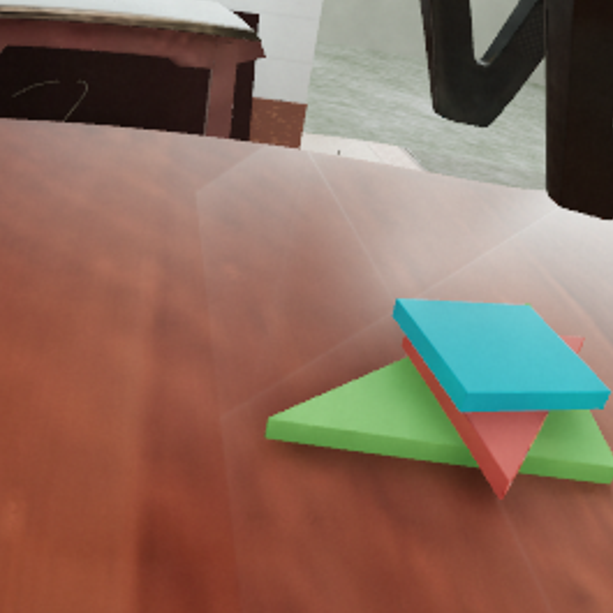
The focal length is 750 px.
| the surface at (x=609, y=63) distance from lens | 107 mm |
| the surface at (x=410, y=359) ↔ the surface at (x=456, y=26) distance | 77 mm |
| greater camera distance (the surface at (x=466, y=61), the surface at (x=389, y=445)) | the surface at (x=466, y=61) |
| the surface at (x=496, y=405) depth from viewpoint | 145 mm |
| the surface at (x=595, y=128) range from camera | 114 mm |
